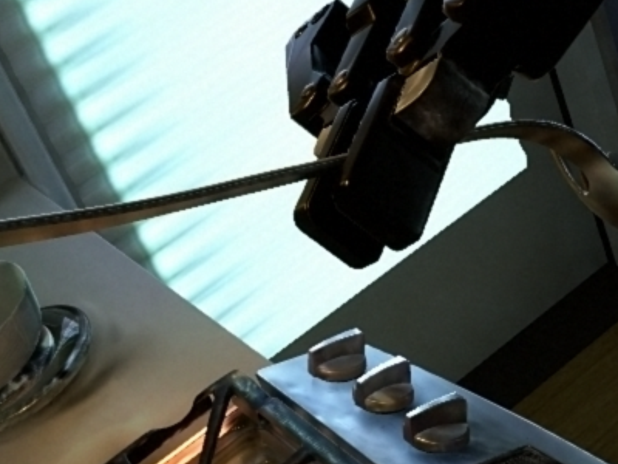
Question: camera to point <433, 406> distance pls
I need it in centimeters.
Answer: 108.0 cm

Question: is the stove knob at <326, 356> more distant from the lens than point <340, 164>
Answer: yes

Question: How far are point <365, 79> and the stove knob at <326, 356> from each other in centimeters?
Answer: 87.0 cm

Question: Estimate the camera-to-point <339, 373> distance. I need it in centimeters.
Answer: 117.9 cm

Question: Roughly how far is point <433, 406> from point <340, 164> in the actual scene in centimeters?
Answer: 79.8 cm

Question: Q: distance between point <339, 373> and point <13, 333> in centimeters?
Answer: 33.1 cm

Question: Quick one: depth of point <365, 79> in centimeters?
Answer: 33.1 cm

